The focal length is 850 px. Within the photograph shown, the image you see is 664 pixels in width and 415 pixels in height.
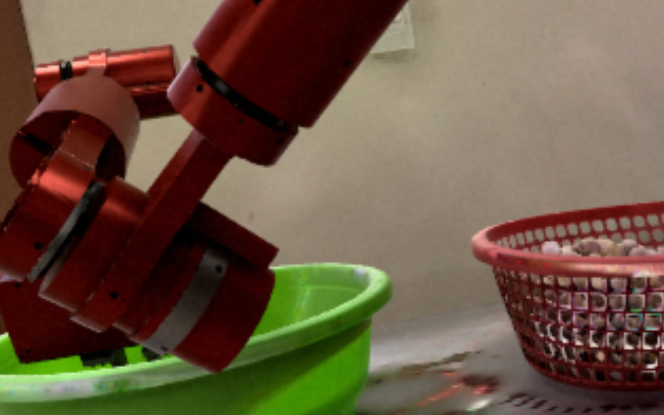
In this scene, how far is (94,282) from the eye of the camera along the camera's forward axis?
416mm

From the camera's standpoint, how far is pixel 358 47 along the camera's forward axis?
38.9 centimetres

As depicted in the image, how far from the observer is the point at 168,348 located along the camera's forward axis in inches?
17.24

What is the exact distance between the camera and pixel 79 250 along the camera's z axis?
1.347 feet

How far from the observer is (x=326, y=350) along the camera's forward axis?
2.445 feet

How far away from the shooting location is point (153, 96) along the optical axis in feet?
2.127

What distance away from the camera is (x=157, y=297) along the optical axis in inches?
16.71
